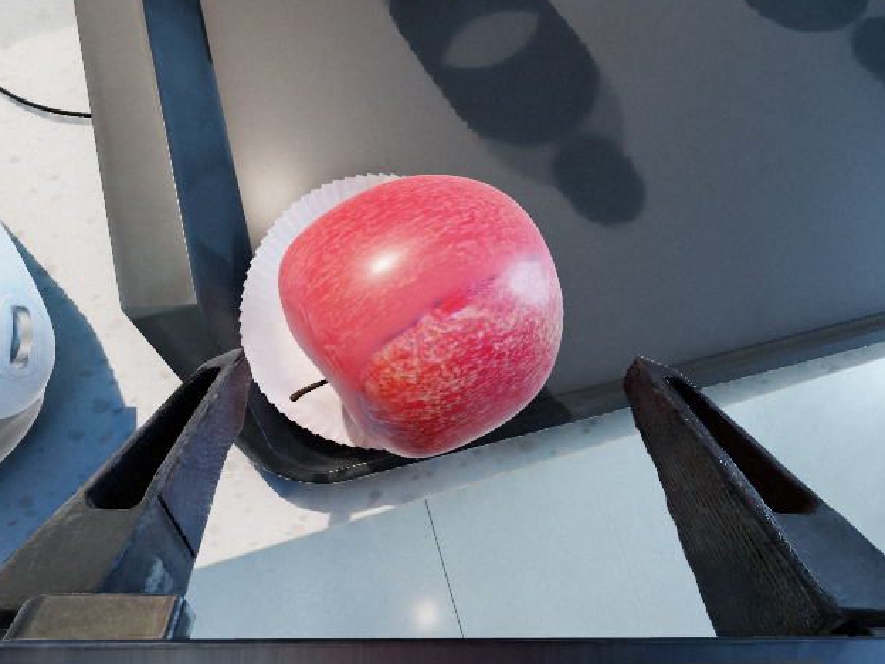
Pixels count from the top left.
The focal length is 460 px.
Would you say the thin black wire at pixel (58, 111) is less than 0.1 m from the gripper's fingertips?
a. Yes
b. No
b.
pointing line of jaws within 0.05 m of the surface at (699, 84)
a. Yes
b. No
b.
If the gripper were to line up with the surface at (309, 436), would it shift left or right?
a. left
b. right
a.
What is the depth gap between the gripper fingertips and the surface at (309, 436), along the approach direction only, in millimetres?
23 mm
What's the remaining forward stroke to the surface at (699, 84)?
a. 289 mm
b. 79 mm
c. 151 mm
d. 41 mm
c.
